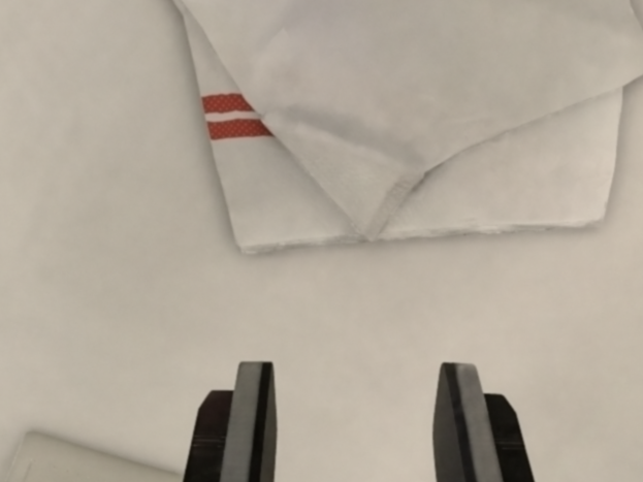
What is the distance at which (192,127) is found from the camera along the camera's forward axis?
33.1 centimetres

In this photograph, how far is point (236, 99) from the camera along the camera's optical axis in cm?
31.5

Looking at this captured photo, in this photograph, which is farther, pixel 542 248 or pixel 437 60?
pixel 542 248

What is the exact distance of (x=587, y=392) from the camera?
42.7 cm

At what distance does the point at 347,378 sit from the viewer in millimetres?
422

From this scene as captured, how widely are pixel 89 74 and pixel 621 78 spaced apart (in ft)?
0.906

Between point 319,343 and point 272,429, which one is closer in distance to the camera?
point 272,429

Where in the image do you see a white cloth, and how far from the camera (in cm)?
(416, 9), 28.7 cm

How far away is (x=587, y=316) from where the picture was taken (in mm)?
391

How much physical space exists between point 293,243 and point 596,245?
184mm

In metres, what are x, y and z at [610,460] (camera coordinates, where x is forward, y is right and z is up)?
(0.468, 0.244, -0.178)

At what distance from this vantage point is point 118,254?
0.373 m

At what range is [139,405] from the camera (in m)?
0.440

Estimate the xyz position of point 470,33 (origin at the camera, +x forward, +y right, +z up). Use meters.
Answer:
(0.291, 0.071, 0.102)

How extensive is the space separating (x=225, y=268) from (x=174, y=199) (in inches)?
2.11

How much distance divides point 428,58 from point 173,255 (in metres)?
0.186

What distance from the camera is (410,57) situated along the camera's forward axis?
29.9 cm
